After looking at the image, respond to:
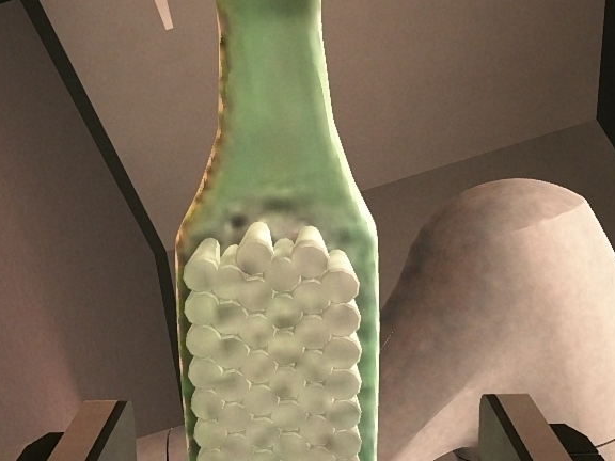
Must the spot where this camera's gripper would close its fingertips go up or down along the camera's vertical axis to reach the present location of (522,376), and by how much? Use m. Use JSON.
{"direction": "down", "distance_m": 0.032}

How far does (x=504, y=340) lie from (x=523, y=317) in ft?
0.046

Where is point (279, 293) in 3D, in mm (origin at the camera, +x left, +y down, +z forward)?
(4, 9, 143)

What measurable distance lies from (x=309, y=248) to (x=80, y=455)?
42 mm

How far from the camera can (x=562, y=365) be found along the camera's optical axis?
450mm

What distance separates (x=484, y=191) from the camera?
1.584ft

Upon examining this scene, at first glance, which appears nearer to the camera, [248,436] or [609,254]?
[248,436]

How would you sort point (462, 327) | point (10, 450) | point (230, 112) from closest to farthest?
point (230, 112)
point (462, 327)
point (10, 450)

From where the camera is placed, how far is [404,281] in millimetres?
491

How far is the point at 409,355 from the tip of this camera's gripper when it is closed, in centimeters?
31.8

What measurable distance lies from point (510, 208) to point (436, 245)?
4.0 cm

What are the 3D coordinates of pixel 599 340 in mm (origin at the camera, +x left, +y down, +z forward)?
(-137, 52, 454)

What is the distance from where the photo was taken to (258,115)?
0.473 feet

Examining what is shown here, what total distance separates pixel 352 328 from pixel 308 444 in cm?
2.1

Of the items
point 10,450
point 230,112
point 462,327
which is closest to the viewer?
point 230,112

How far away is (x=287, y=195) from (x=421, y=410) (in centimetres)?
32.1

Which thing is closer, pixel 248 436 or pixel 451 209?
pixel 248 436

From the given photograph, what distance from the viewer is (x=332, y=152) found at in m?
0.146

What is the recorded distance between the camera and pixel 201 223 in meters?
0.150

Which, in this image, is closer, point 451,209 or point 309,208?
point 309,208

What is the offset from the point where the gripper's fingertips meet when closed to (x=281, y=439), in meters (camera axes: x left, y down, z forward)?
(0.004, -0.004, 0.001)

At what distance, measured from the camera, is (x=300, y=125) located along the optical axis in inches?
5.70

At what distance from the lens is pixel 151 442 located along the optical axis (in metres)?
0.494

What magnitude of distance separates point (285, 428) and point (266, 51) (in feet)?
0.188

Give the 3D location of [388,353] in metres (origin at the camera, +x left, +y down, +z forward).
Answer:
(-0.039, 0.060, 0.471)

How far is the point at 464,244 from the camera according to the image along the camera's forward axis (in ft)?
1.513

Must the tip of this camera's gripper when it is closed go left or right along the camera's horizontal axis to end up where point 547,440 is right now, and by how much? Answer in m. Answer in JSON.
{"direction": "right", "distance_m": 0.032}
